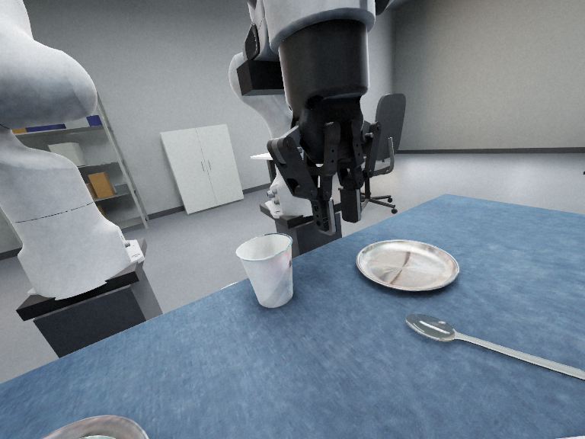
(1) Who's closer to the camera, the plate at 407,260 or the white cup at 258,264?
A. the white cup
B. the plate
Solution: A
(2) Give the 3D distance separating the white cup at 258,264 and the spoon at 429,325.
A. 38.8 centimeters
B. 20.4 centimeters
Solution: B
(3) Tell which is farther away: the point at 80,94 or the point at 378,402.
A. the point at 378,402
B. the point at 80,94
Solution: B
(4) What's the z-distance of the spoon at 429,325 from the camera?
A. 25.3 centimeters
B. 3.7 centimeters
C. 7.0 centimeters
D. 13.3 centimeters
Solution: A
